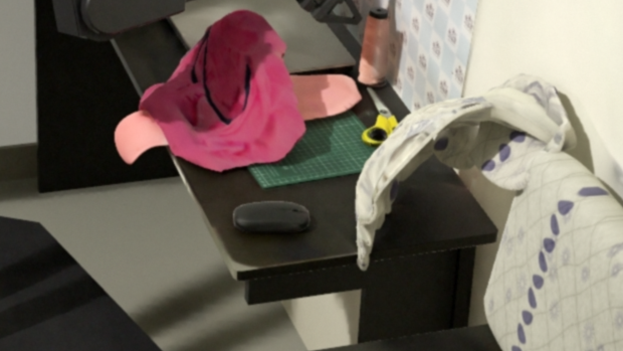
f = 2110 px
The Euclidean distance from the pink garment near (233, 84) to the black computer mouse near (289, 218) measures 32 centimeters.
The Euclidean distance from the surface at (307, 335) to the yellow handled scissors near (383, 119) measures 85 centimeters.
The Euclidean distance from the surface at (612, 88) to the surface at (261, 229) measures 58 centimeters.
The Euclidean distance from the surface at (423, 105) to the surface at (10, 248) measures 94 centimeters.
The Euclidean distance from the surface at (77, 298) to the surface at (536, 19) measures 118 centimeters.
